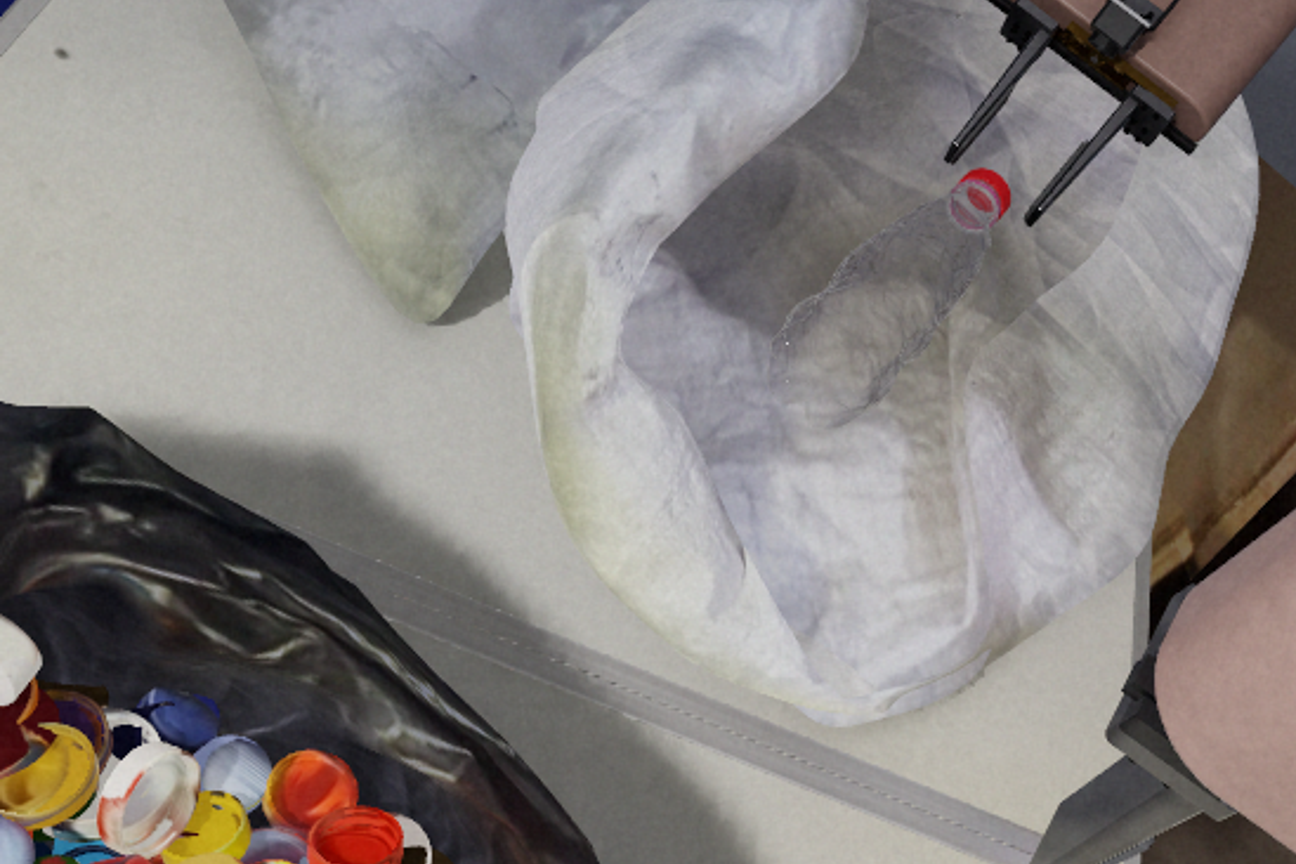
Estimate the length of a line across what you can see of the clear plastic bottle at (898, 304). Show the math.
Physical size ≈ 5.8 cm
Endpoints: (845, 259), (933, 334)
Apparent size = √((933 - 845)² + (334 - 259)²) = 116 px
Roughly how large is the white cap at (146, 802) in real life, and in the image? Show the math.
Physical size ≈ 3.2 cm
Endpoints: (121, 854), (175, 746)
Apparent size = √((175 - 121)² + (854 - 746)²) = 121 px
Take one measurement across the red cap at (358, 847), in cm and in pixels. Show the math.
Physical size ≈ 2.8 cm
Endpoints: (306, 847), (403, 847)
Apparent size = 403 - 306 = 97 px
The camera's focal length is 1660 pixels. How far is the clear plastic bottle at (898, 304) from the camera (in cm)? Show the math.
Depth = focal length · physical size / apparent size = 1660 · 5.8 / 116 = 83.0 cm
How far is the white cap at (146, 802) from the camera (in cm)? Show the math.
Depth = focal length · physical size / apparent size = 1660 · 3.2 / 121 = 43.9 cm
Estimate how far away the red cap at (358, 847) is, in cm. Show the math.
Depth = focal length · physical size / apparent size = 1660 · 2.8 / 97 = 47.9 cm
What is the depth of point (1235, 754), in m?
0.281
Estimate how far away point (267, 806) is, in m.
0.497
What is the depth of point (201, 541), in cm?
48.1
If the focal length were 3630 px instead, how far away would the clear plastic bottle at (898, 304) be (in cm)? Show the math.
Depth = focal length · physical size / apparent size = 3630 · 5.8 / 116 = 181.5 cm
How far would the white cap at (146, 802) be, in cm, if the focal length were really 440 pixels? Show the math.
Depth = focal length · physical size / apparent size = 440 · 3.2 / 121 = 11.6 cm
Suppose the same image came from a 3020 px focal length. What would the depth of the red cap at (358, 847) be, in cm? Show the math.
Depth = focal length · physical size / apparent size = 3020 · 2.8 / 97 = 87.2 cm
